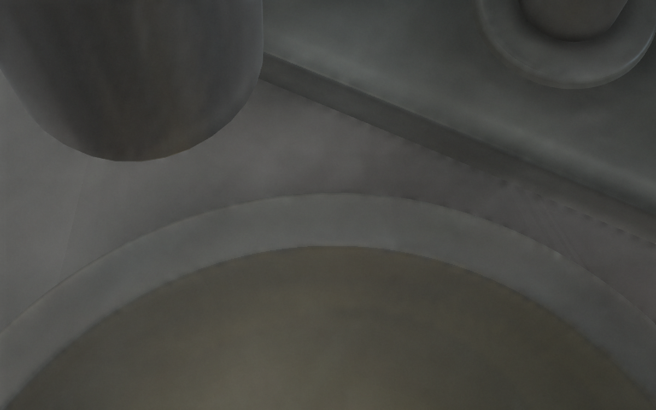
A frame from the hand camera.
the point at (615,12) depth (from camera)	13.6 cm.
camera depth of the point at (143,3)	3.8 cm.
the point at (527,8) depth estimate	14.2 cm.
